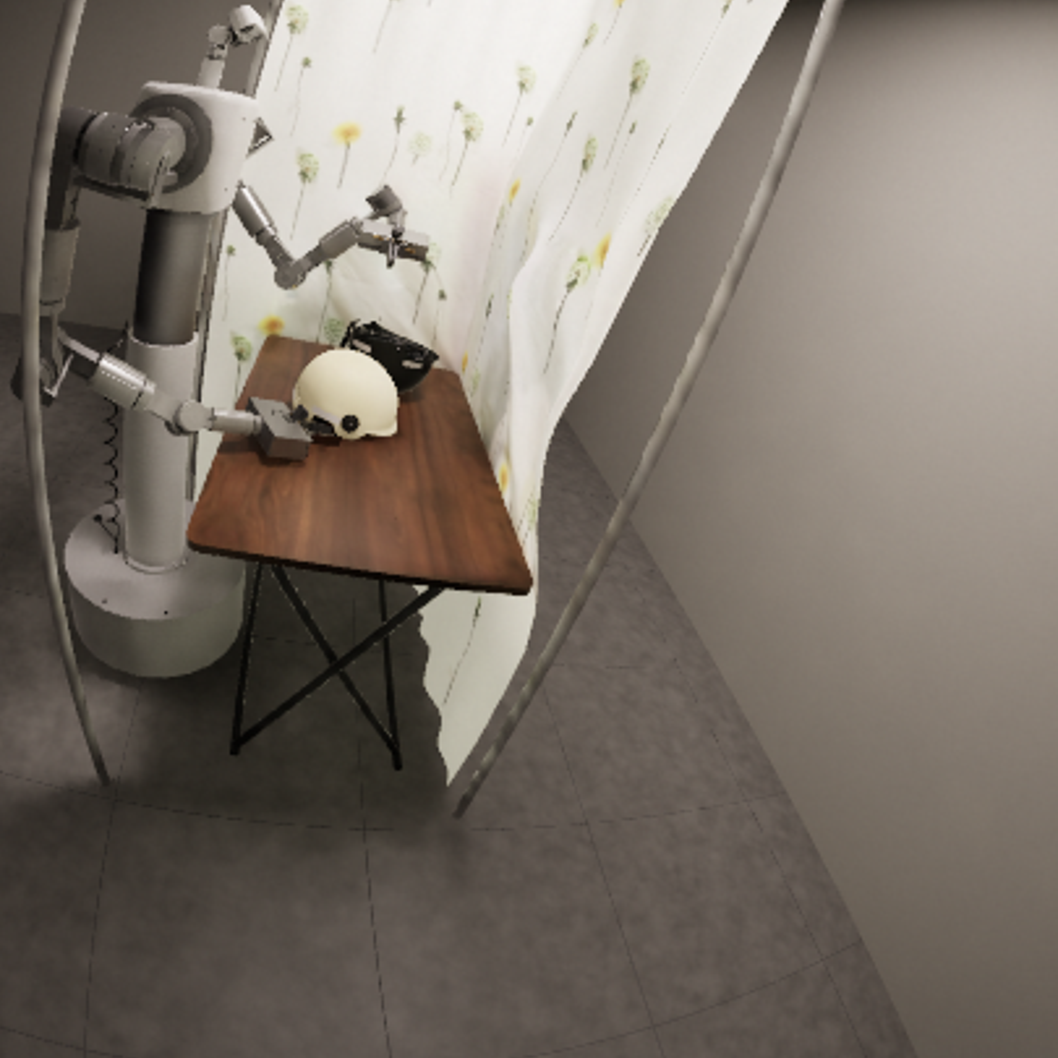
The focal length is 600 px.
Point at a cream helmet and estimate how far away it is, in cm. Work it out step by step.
Pixel: (353, 382)
Edges: (293, 394), (397, 394)
Span in the image = 397 - 293 = 104 px
Physical span ~ 23.4 cm
Distance from the camera = focal length * physical span / span in the image = 600 * 23.4 / 104 = 135.0 cm
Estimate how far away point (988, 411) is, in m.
1.26
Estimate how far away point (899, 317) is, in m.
1.59
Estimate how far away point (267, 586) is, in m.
1.84
